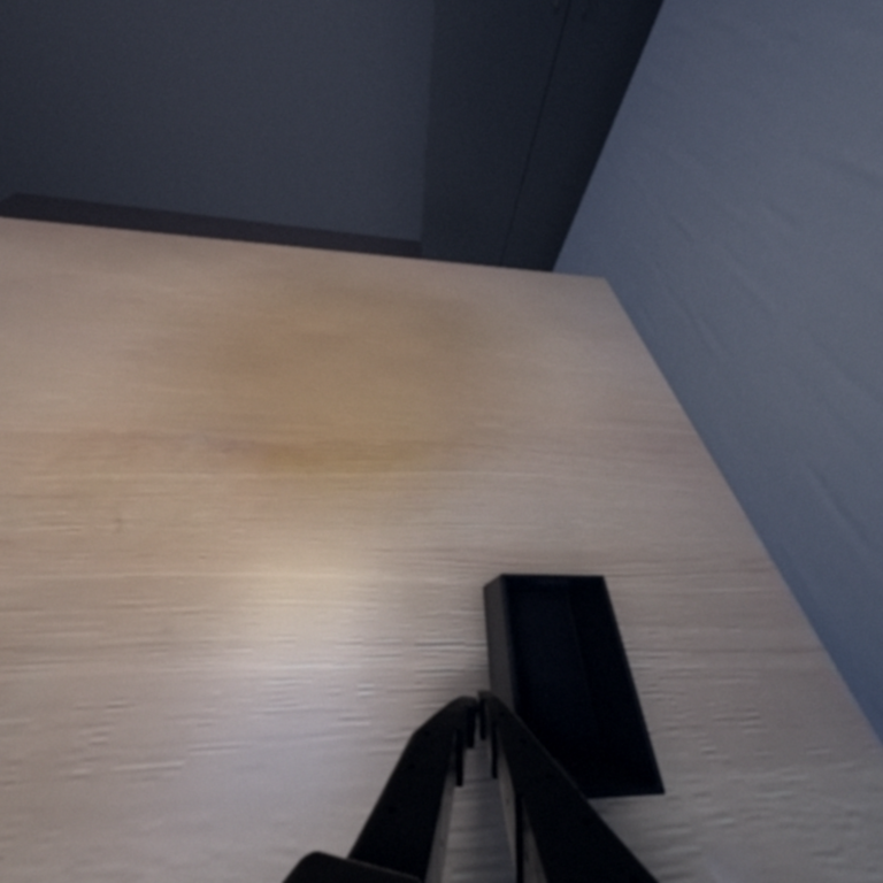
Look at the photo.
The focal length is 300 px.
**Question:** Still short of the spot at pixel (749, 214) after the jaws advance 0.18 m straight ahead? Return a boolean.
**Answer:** False

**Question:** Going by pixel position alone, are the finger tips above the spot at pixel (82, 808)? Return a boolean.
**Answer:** True

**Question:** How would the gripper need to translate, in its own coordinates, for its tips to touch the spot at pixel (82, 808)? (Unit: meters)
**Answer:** Left 0.127 m / down 0.047 m / forward 0.012 m

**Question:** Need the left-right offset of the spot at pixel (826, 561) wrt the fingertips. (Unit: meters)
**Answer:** Right 0.276 m

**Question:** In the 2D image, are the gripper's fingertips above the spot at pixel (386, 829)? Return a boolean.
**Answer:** True

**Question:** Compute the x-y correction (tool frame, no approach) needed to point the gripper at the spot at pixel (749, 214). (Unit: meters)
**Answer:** Right 0.286 m / up 0.308 m

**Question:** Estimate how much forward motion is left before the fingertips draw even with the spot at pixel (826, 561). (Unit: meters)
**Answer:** ~0.110 m

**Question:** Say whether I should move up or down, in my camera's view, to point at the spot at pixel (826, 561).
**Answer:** Up

